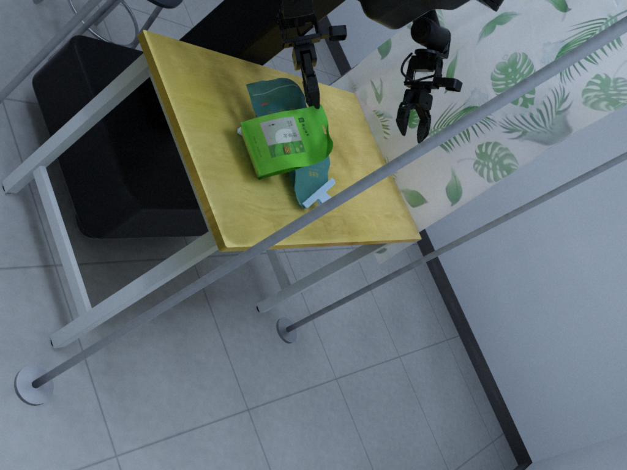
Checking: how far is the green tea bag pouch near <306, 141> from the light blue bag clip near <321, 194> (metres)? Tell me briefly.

Somewhere around 0.19 m.

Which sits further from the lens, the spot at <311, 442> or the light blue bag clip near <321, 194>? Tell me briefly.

The spot at <311, 442>, by depth.

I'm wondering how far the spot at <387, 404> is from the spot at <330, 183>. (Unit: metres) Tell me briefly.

I'd say 1.56 m.

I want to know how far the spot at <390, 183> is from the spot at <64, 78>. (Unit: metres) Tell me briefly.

Close to 1.13 m.

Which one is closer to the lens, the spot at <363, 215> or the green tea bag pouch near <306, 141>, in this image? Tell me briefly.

The green tea bag pouch near <306, 141>, it seems.

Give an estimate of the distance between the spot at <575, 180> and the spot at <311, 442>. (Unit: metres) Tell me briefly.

roughly 1.36 m

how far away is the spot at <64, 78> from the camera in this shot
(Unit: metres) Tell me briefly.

The spot at <64, 78> sits about 2.19 m away.

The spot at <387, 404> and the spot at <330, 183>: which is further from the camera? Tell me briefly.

I'd go with the spot at <387, 404>.

